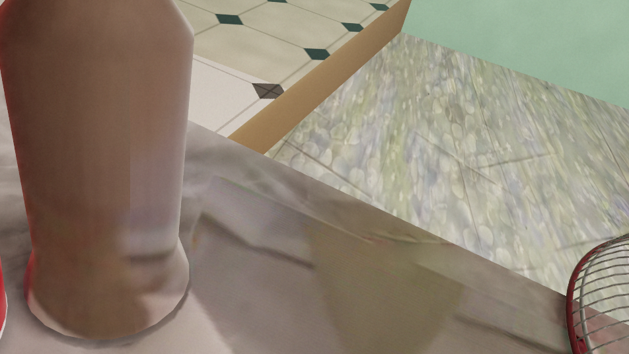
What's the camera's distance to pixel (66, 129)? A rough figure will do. Close to 17 cm.
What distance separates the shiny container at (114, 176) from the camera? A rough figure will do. Roughly 19 cm.
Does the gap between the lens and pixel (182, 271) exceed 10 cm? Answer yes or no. Yes.
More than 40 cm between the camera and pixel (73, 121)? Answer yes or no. No.
